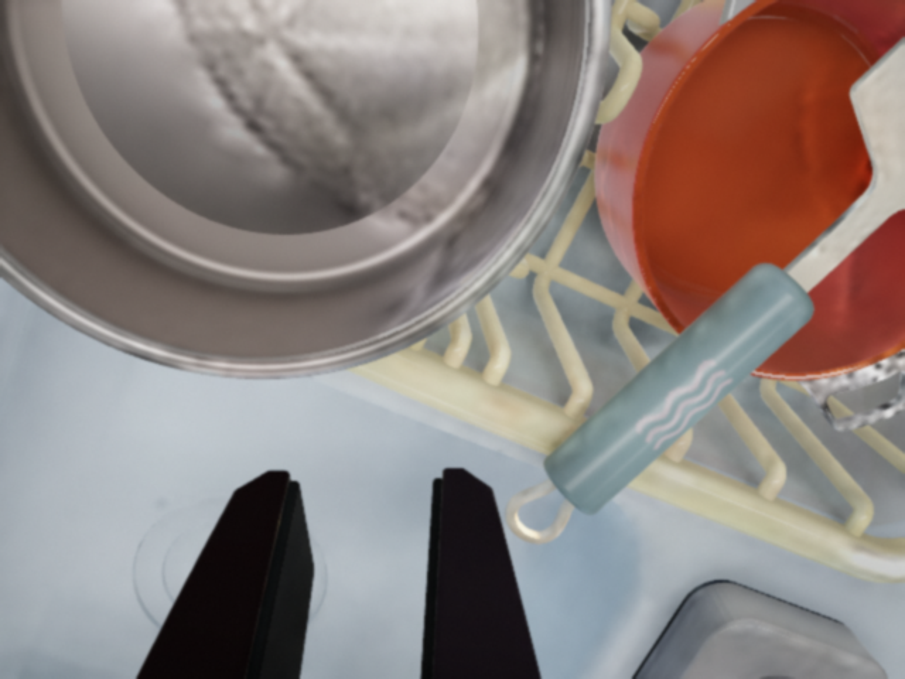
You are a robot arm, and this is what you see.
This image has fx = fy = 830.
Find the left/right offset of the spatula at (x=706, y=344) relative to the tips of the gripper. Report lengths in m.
0.062 m to the right.
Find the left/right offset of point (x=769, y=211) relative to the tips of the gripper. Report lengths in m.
0.098 m to the right.
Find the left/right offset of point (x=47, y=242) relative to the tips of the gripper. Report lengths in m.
0.048 m to the left.
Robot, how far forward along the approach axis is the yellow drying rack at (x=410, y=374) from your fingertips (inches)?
1.5 in.
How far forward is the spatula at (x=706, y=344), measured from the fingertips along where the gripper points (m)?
0.035 m.
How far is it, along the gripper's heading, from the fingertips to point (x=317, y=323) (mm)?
26 mm.
